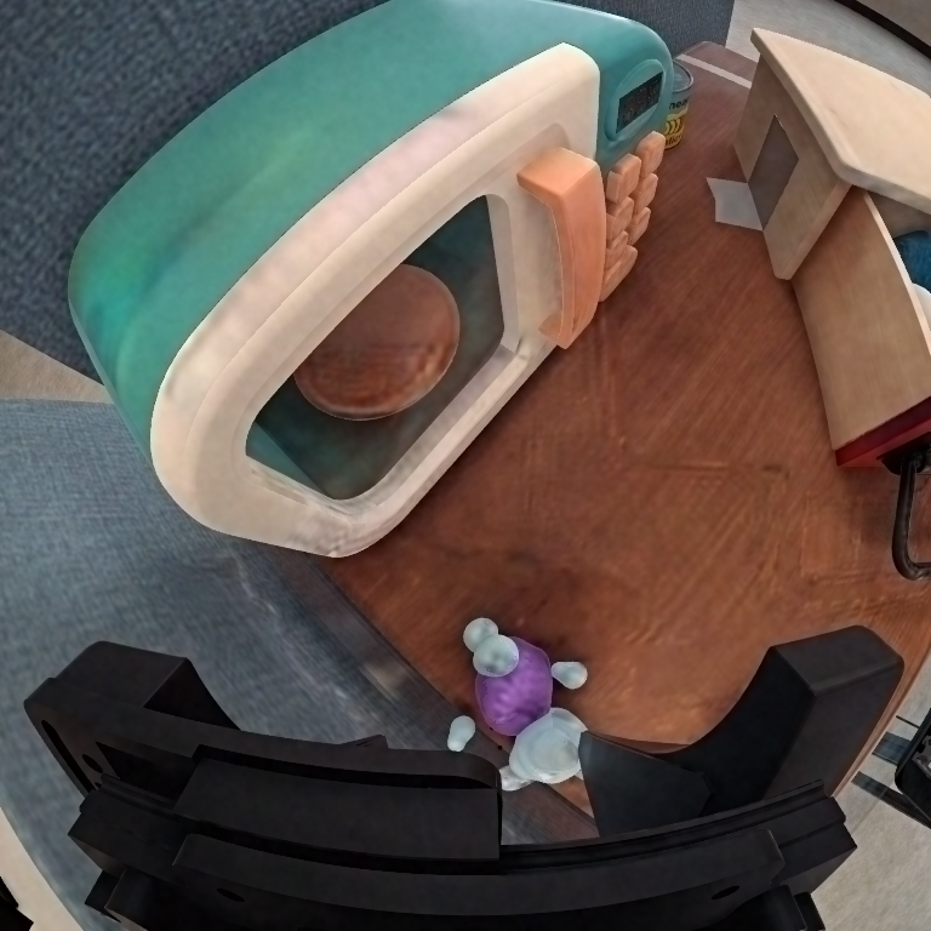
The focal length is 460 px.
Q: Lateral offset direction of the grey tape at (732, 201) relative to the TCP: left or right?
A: right
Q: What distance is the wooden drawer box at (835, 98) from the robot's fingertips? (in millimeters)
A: 338 mm
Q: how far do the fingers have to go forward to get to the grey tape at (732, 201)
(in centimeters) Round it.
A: 16 cm
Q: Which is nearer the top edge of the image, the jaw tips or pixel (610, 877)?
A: the jaw tips
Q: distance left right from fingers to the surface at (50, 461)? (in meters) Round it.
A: 0.28 m left
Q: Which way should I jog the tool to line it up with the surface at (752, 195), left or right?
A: right
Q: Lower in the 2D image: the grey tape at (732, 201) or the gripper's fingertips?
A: the gripper's fingertips
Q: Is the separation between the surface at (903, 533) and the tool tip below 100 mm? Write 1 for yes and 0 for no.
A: 0
